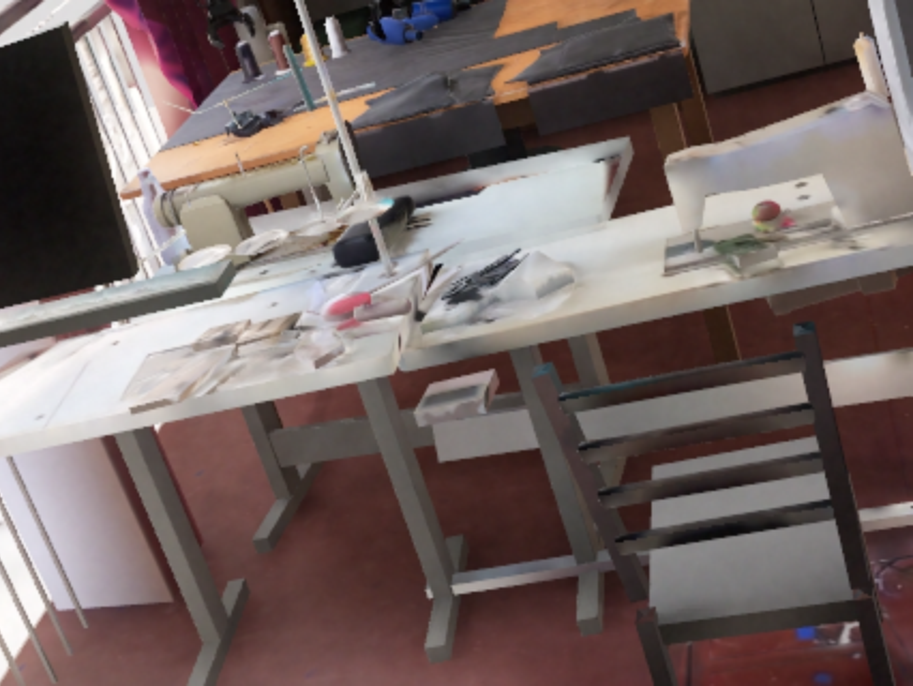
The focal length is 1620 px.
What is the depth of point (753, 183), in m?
3.007
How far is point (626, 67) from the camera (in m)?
3.826
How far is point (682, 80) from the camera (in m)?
3.813
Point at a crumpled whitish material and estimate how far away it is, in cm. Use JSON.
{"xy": [474, 299], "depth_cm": 324.9}
